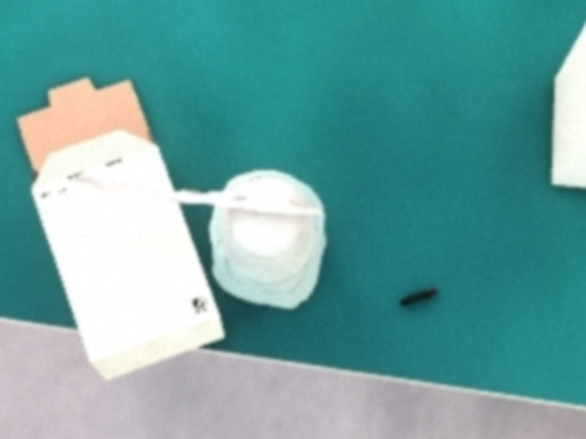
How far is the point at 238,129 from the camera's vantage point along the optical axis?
182.5 centimetres

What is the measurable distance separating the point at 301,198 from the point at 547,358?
16.22 inches

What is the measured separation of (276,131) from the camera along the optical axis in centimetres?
182.5

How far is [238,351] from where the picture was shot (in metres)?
1.746

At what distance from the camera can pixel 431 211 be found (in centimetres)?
179.8

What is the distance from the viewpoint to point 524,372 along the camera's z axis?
1742 millimetres

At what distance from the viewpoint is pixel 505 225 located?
179.3cm

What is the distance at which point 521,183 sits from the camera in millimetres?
1808

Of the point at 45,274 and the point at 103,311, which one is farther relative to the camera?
the point at 45,274

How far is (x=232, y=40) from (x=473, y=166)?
375 millimetres

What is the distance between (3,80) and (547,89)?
0.745 meters

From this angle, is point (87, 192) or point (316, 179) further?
point (316, 179)

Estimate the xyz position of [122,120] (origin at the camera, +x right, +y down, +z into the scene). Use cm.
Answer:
(-23.0, -13.3, 182.1)

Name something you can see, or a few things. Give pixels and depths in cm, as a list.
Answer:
- open white carton (106, 259): 162.0 cm
- translucent rounded container (286, 221): 157.6 cm

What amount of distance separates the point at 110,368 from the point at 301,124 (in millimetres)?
426

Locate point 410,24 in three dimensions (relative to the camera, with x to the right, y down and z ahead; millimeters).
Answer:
(163, -270, 1866)

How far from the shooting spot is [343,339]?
1.752 meters
